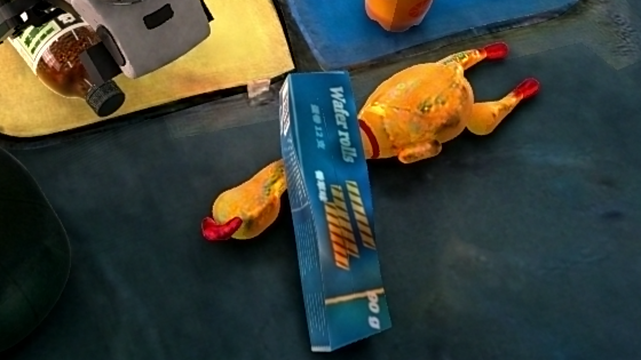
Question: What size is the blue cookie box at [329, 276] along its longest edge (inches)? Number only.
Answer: 8.2

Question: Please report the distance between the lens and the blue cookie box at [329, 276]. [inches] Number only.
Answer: 31.5

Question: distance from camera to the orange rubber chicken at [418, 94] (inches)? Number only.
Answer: 35.0

